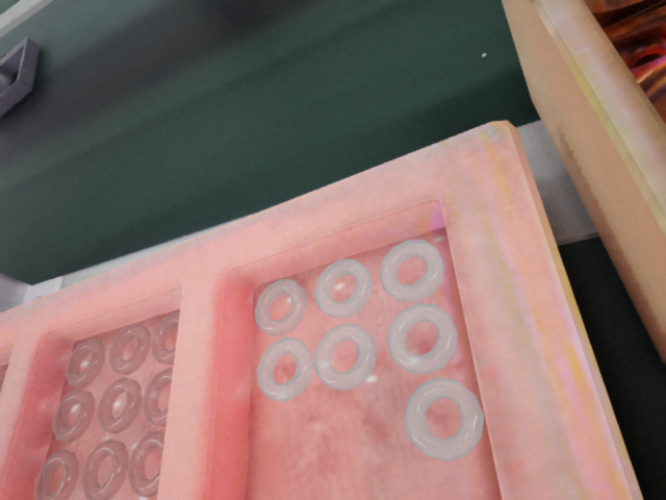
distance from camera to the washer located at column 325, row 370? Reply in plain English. Its depth is about 12.2cm.
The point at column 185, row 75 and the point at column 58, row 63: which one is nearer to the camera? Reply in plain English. the point at column 185, row 75
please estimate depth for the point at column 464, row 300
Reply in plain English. The camera is 10.2cm from the point at column 464, row 300.
